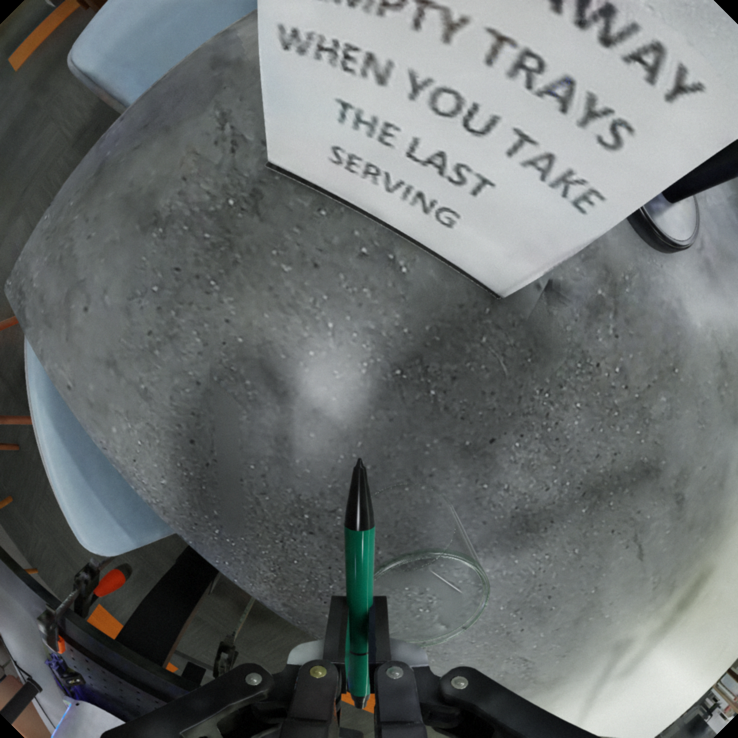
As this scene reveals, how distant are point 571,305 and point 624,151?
0.163 meters

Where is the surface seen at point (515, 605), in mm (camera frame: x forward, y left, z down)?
(256, -139, 224)

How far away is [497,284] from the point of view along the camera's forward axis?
8.84 inches

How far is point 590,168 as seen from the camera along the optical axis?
108 millimetres

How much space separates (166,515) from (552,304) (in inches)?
14.04

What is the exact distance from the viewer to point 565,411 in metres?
0.244

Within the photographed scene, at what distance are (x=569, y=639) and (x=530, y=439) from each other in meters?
0.275

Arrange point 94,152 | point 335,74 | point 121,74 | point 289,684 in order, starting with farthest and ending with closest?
1. point 121,74
2. point 94,152
3. point 335,74
4. point 289,684

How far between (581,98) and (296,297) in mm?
204

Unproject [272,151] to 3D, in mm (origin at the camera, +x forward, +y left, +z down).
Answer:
(210, 69, -156)

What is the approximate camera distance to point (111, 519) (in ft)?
1.143

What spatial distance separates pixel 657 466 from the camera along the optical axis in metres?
0.252

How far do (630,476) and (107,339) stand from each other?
478 mm

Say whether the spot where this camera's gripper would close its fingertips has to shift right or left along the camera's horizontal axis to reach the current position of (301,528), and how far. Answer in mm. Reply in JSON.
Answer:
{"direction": "left", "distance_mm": 48}

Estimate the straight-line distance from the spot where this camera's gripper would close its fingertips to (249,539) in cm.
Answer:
15.9

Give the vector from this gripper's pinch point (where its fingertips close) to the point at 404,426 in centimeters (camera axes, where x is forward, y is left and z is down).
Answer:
(12.2, -2.9, -6.1)

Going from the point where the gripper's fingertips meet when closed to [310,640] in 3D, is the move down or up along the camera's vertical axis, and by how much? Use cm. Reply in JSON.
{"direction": "down", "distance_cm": 119.2}

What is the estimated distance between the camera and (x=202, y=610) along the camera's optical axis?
1270 mm

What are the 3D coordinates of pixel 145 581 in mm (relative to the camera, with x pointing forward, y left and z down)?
(1254, 1112, 1057)

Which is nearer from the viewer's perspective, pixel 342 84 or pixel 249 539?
pixel 342 84

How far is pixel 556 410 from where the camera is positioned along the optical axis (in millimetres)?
244

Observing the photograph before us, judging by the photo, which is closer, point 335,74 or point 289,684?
point 289,684

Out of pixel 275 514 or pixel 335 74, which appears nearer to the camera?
pixel 335 74

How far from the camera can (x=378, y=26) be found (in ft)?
0.310

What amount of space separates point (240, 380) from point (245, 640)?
1787 mm

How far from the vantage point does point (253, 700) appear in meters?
0.062

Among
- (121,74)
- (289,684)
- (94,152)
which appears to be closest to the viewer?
(289,684)
